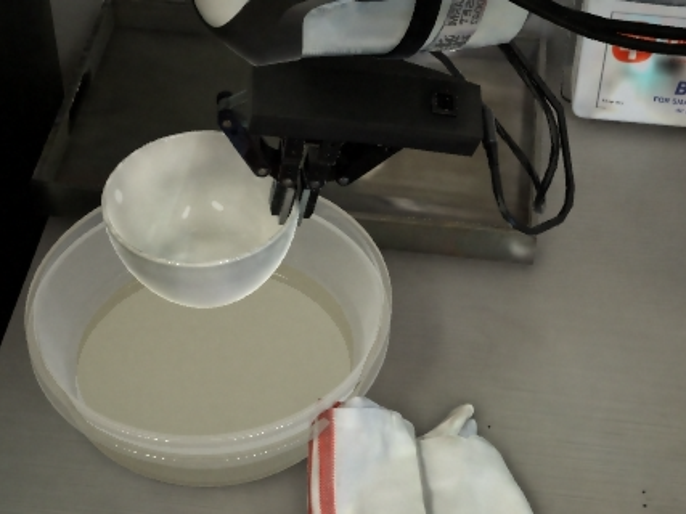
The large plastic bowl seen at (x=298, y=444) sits 964 mm from the camera.
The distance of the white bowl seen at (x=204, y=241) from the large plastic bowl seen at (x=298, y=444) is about 162 mm.
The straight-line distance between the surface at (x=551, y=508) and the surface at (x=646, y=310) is 210 mm.
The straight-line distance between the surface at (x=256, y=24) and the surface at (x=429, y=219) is 512 mm.
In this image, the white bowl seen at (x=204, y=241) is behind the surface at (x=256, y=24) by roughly 363 mm.
